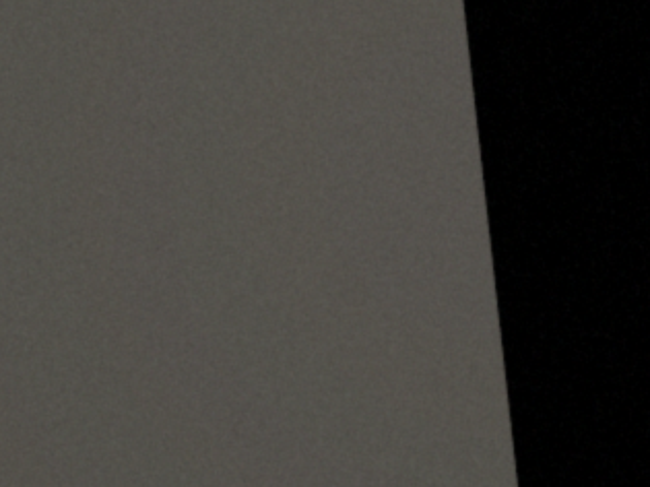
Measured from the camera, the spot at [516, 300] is 36.7 inches away.
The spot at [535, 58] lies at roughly 32.5 inches from the camera.
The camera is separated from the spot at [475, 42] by 32.3 inches.
